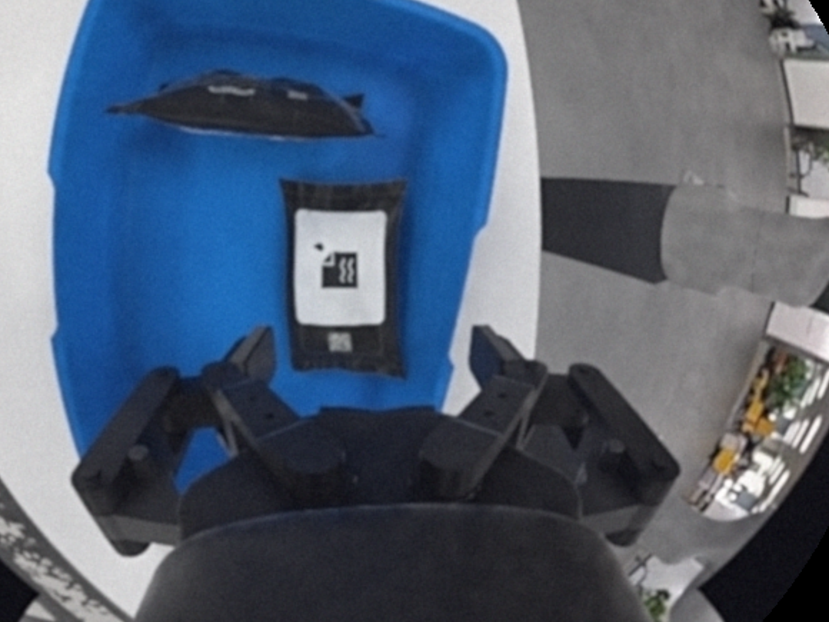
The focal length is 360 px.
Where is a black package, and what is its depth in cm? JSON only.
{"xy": [352, 258], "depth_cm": 21.4}
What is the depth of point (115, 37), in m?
0.128
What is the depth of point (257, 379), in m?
0.090
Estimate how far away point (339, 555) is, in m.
0.024
